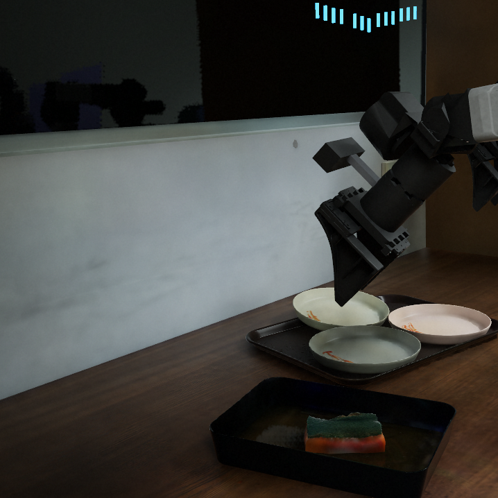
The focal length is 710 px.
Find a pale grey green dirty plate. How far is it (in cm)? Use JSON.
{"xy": [377, 358], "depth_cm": 115.9}
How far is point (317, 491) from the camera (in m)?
0.790
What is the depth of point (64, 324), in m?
1.117
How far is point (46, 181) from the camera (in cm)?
106.5
